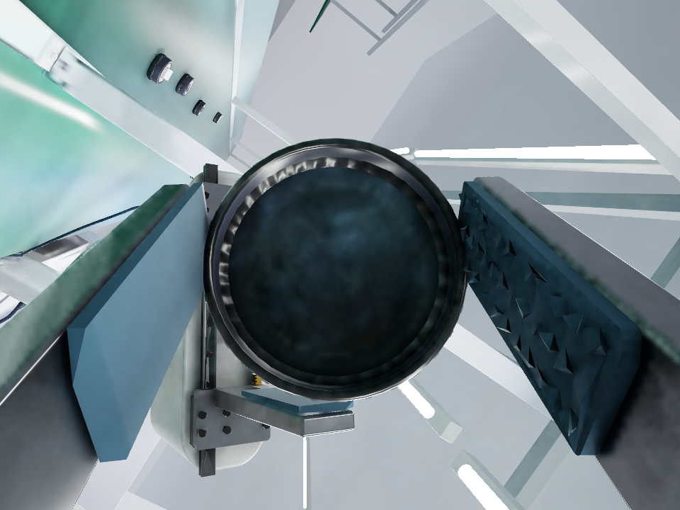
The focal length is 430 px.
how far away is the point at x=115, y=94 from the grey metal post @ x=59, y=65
Approx. 65 mm.

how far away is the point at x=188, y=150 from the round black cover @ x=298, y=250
Approx. 461 mm.

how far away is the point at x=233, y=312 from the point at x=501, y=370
Approx. 654 mm.

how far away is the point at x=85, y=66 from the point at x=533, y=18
Approx. 557 mm.

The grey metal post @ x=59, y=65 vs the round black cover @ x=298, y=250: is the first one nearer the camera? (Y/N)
N.

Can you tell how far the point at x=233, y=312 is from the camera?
Approx. 95 mm.

